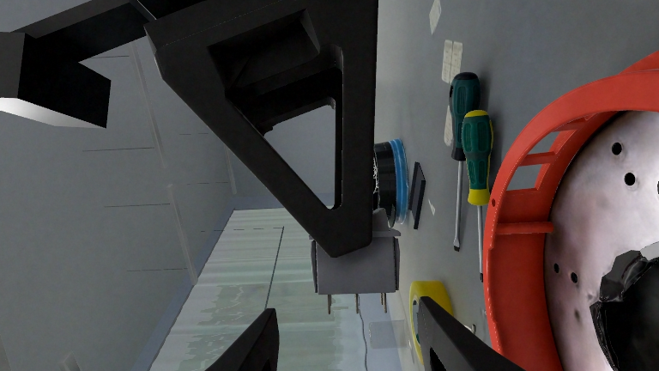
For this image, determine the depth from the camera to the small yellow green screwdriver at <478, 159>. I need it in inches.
14.9 in from the camera.

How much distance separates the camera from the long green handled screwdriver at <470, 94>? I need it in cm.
39.6 cm.

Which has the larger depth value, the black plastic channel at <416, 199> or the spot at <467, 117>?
Farther: the black plastic channel at <416, 199>

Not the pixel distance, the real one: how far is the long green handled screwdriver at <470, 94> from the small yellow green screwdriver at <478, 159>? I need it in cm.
My estimate is 7.9 cm.

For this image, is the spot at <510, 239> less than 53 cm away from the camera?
Yep

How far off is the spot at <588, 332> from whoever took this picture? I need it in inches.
Roughly 8.0 in from the viewpoint.

